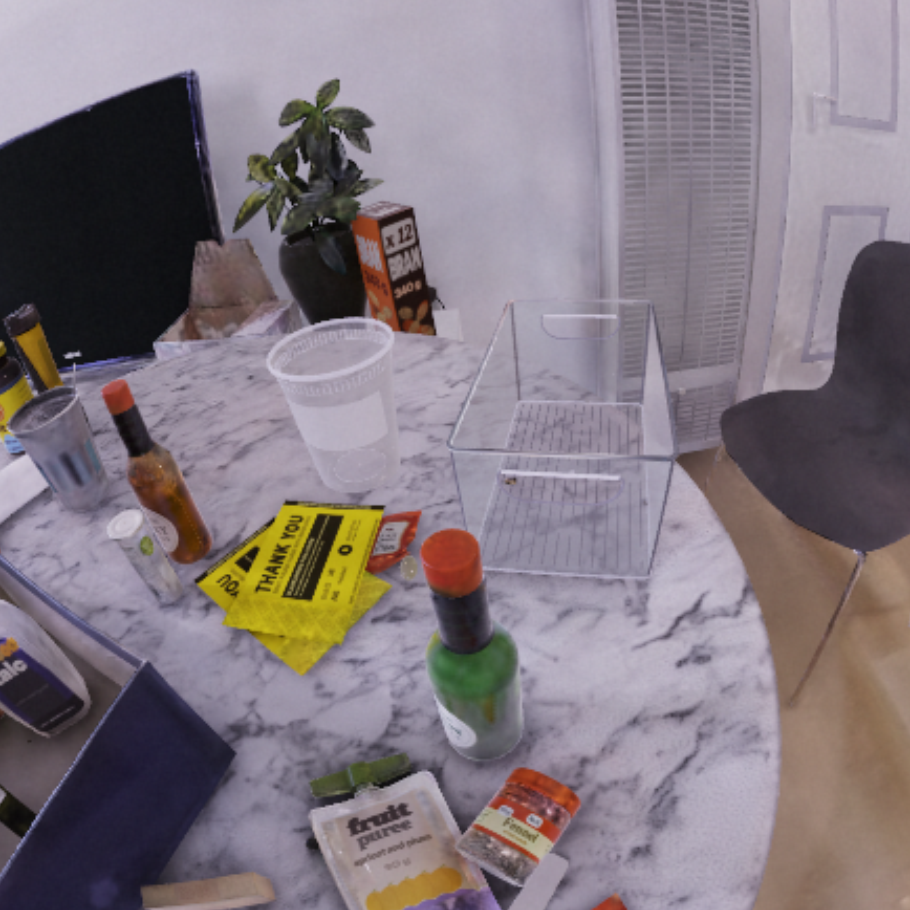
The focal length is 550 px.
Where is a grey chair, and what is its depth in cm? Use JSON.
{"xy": [846, 464], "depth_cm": 88.2}
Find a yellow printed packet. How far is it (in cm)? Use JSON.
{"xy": [302, 571], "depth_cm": 42.4}
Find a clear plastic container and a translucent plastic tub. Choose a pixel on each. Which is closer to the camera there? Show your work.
Clear plastic container: at (613, 466), depth ≈ 33.6 cm
Translucent plastic tub: at (359, 386), depth ≈ 45.2 cm
Comparison: 33.6 < 45.2
Closer: clear plastic container
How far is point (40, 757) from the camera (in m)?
0.249
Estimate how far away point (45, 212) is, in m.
0.922
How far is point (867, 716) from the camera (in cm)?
80.7
